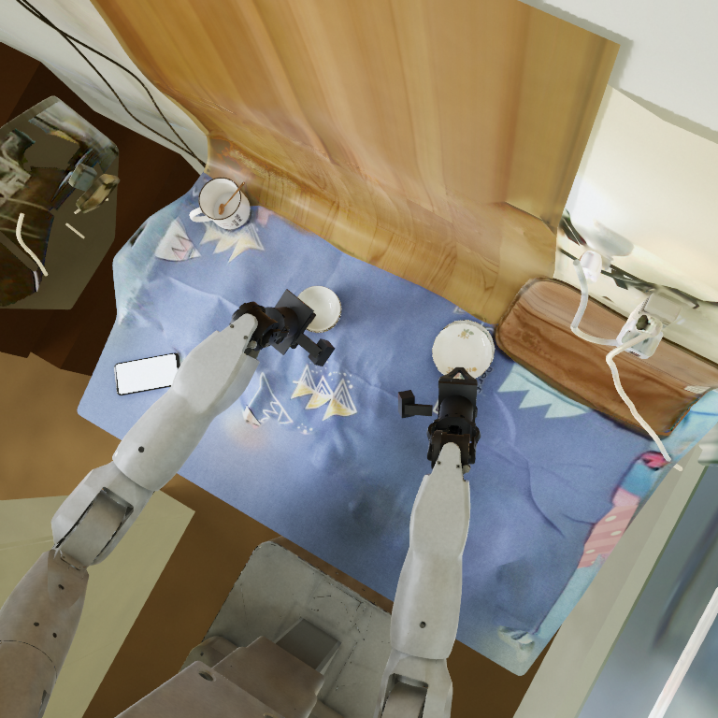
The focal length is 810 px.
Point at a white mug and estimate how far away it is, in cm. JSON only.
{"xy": [227, 187], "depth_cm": 165.0}
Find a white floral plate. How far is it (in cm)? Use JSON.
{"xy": [445, 351], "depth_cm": 155.9}
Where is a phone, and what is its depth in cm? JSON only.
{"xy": [150, 374], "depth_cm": 164.9}
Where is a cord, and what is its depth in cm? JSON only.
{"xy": [624, 397], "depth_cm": 129.0}
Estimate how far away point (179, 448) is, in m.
1.324
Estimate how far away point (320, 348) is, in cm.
144.2
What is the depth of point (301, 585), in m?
2.056
